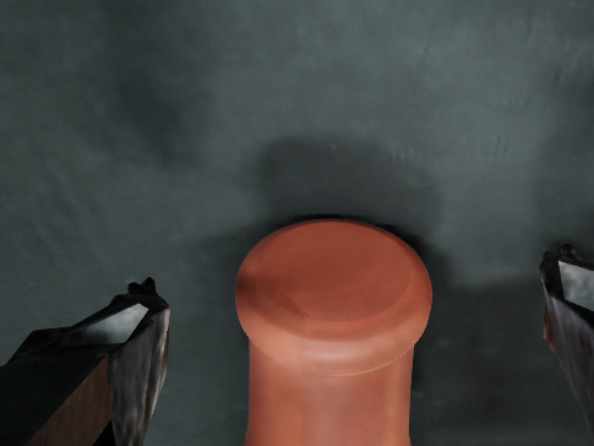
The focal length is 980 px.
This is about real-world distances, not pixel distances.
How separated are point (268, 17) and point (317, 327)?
0.148 ft

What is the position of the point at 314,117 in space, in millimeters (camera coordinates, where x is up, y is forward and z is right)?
(16, 150, 3)

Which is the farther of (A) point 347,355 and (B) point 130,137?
(B) point 130,137

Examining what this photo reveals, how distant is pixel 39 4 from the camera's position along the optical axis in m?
0.15

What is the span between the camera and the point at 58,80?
0.16 meters

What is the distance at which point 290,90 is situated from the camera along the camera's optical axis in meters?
0.15

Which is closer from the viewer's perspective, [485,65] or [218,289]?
[485,65]

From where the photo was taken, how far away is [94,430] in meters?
0.12

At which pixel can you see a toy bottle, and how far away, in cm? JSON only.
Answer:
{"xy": [328, 293], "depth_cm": 14.2}

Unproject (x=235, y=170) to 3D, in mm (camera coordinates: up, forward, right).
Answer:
(8, 160, -10)

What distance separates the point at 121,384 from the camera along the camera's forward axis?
12.5 cm

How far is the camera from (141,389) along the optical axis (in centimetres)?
12.9

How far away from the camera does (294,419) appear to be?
0.489ft

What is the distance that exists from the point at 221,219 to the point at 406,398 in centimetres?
4.3

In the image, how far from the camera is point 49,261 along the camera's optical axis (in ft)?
0.61

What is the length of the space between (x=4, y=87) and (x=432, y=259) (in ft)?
0.25

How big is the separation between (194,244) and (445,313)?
0.148 feet

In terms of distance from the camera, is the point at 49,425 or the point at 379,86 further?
the point at 379,86
